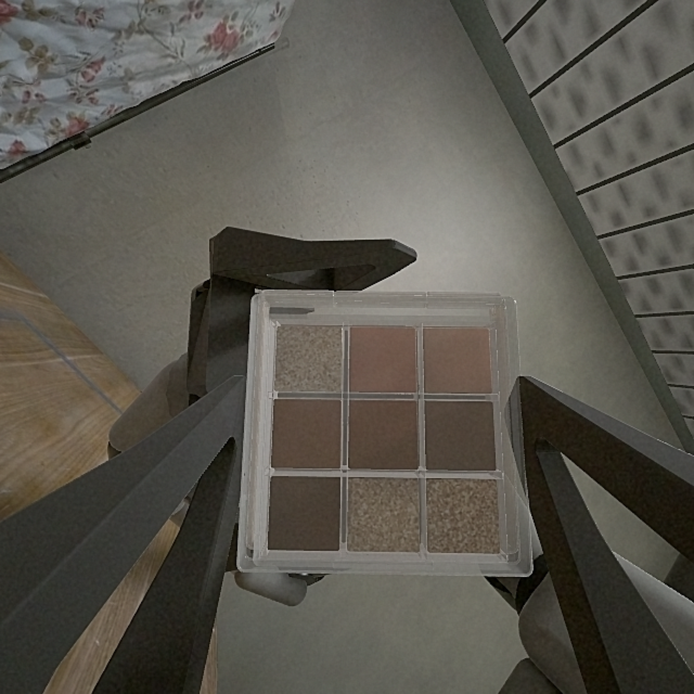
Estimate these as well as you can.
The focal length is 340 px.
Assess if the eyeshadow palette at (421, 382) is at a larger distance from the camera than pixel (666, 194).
no
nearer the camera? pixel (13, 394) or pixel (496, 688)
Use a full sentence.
Of pixel (13, 394) and pixel (496, 688), the camera is closer to pixel (13, 394).
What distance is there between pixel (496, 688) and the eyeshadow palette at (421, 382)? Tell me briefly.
Straight-line distance, pixel (496, 688) to the eyeshadow palette at (421, 382): 1.785 meters.
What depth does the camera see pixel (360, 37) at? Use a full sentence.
Along the camera's viewing axis, pixel (360, 37) is 1.049 meters out.
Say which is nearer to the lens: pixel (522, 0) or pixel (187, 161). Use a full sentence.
From the camera's viewpoint, the closer of pixel (522, 0) and pixel (187, 161) is pixel (187, 161).
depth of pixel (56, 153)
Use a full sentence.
The depth of pixel (56, 153) is 0.749 meters.
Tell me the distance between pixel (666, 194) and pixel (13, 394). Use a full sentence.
The segment joining pixel (666, 194) and pixel (13, 394) has a length of 1.658 meters.
